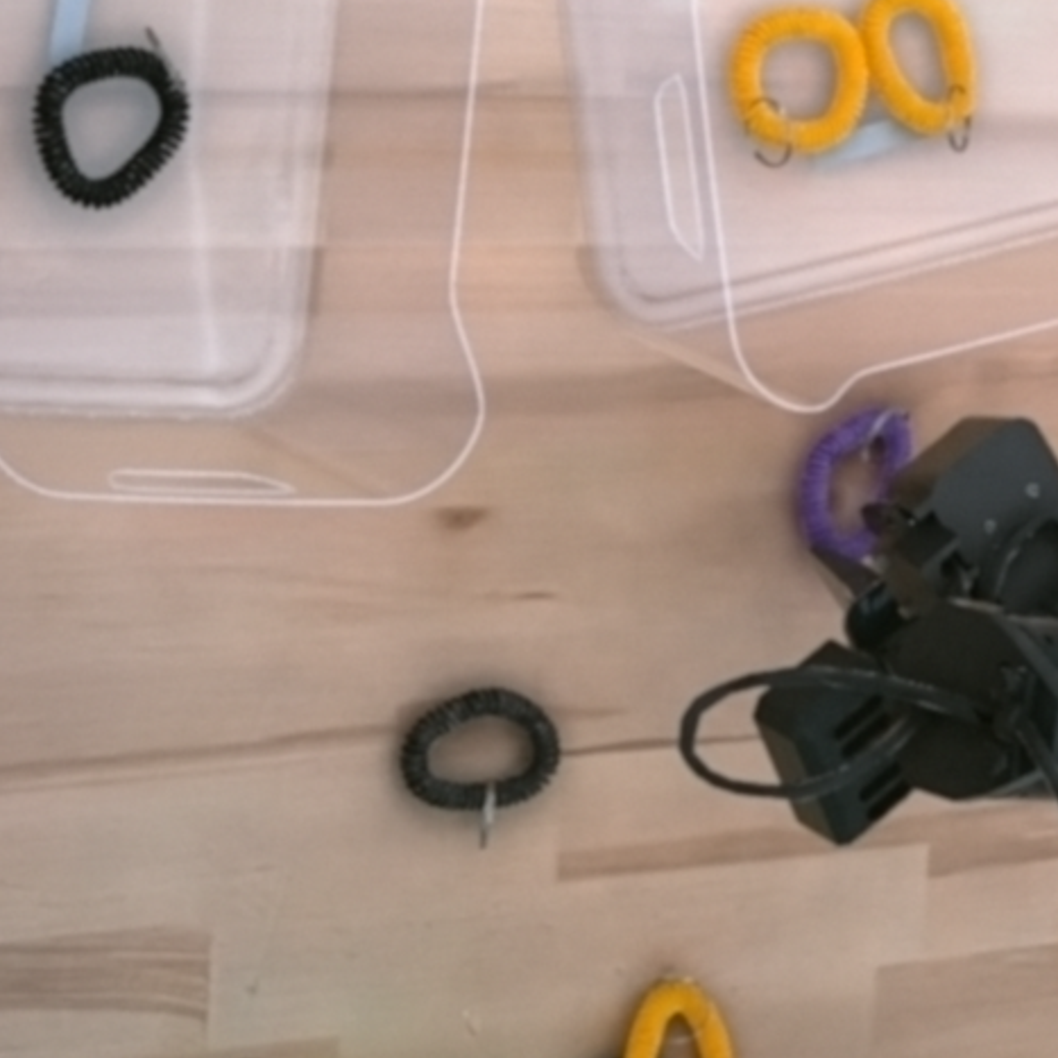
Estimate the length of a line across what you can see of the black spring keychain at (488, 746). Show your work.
Real size ≈ 5.0 cm
Edge pixels: (429, 806), (533, 702)
Size in the image = √((533 - 429)² + (806 - 702)²) = 147 px
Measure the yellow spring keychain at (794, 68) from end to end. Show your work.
Real size ≈ 5.2 cm
Edge pixels: (772, 11), (826, 147)
Size in the image = √((826 - 772)² + (147 - 11)²) = 146 px
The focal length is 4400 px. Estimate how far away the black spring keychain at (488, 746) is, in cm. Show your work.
Distance from the camera = focal length × real size / size in the image = 4400 × 5.0 / 147 = 149.7 cm
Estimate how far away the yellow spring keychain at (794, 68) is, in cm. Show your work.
Distance from the camera = focal length × real size / size in the image = 4400 × 5.2 / 146 = 156.7 cm
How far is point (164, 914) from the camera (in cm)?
143.9
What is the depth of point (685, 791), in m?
1.55
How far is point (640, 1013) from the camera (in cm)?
153.9
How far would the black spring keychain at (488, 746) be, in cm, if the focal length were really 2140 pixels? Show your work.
Distance from the camera = focal length × real size / size in the image = 2140 × 5.0 / 147 = 72.8 cm
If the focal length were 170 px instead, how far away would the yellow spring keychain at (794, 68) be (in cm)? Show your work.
Distance from the camera = focal length × real size / size in the image = 170 × 5.2 / 146 = 6.1 cm
